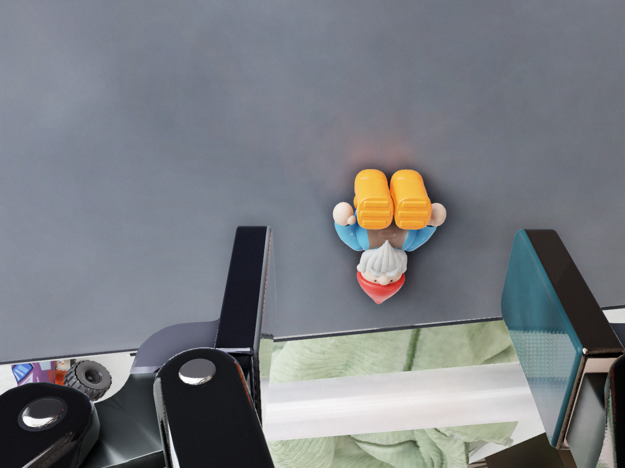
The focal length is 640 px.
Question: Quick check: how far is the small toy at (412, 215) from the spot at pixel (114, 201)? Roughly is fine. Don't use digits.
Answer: seven centimetres

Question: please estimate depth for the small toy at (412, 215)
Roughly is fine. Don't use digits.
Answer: fourteen centimetres

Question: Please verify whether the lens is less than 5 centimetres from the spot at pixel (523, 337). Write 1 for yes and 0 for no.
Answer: 0

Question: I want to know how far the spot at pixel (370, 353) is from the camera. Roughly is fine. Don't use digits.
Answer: thirty-six centimetres

